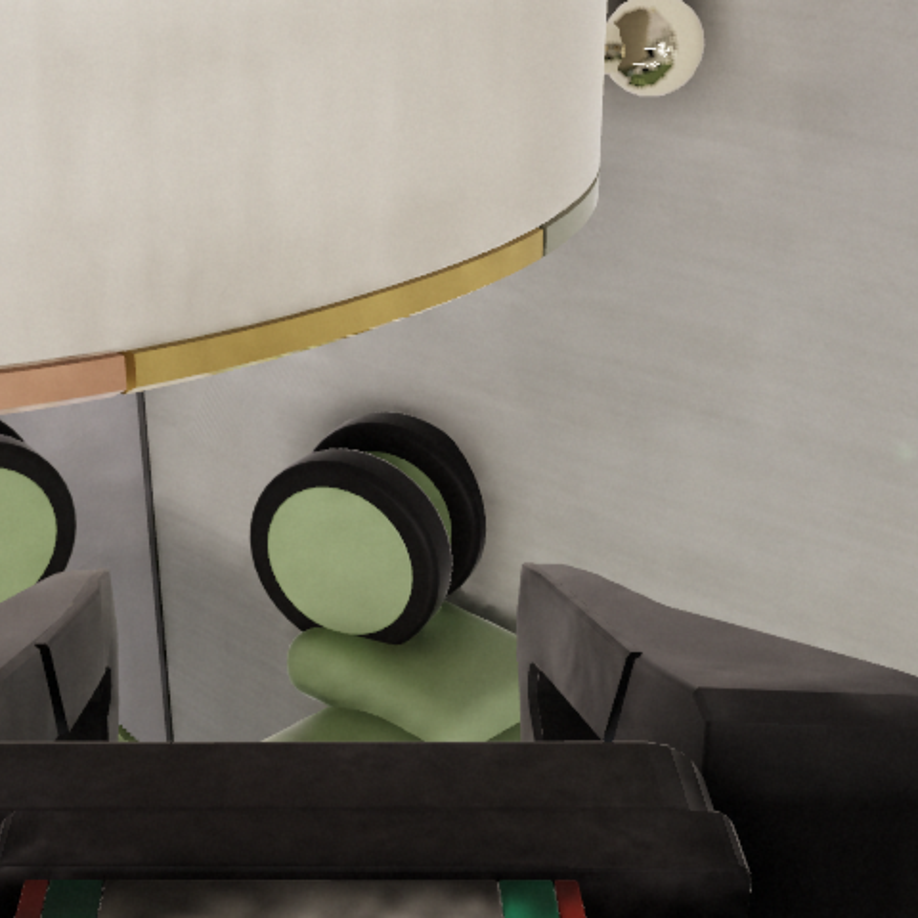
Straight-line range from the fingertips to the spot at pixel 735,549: 22.2cm.
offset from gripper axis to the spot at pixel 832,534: Right 11.3cm / down 7.3cm.
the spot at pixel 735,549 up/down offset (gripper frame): Down 8.7cm.
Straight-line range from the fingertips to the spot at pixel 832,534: 21.1cm.
